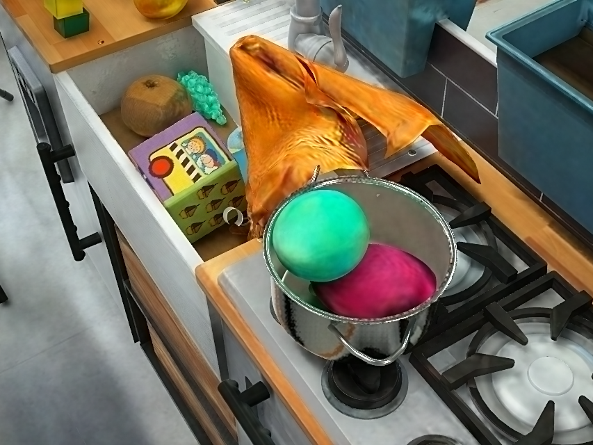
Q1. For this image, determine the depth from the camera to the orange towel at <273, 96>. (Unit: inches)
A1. 25.8 in

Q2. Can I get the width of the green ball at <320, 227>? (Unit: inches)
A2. 2.5 in

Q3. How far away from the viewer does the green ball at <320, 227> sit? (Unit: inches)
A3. 21.0 in

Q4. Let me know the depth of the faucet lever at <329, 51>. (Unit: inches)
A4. 30.2 in

